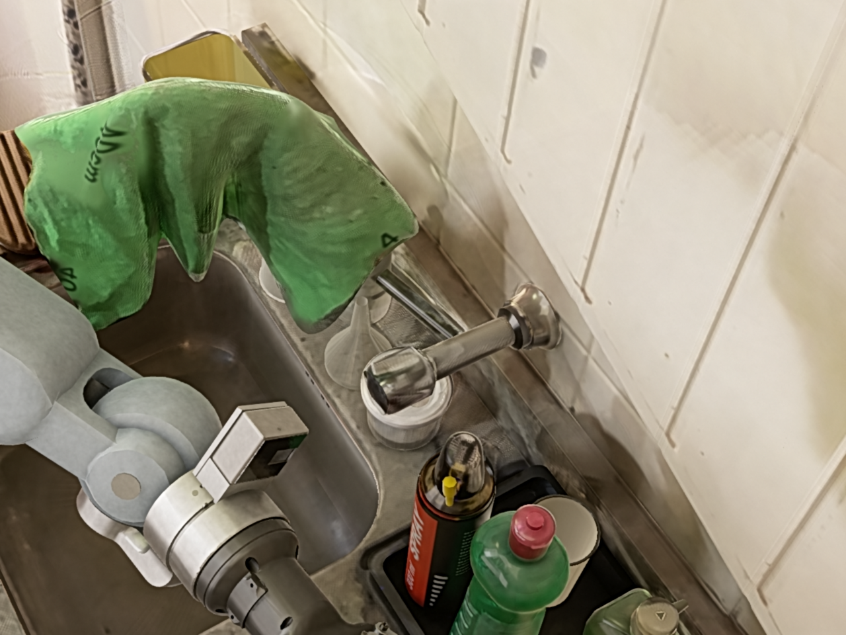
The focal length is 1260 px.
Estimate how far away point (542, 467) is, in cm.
109.7
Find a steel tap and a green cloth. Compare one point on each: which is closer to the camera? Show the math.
Steel tap: pixel (525, 321), depth ≈ 102.5 cm
Green cloth: pixel (133, 147), depth ≈ 87.0 cm
Depths: 87.0 < 102.5
Closer: green cloth
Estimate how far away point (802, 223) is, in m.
0.612
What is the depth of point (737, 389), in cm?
71.9
